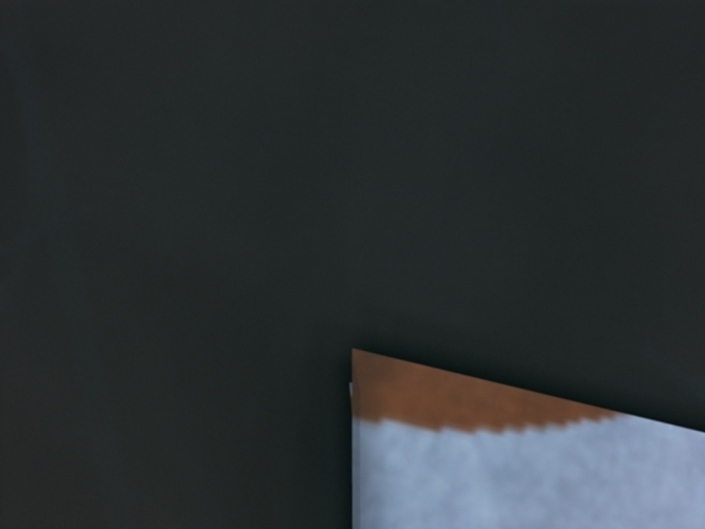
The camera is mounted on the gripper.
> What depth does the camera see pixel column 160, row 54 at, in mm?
135 mm
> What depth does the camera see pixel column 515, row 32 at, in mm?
133 mm
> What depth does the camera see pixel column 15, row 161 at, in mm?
132 mm
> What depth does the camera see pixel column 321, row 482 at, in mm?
122 mm
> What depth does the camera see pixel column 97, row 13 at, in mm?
137 mm
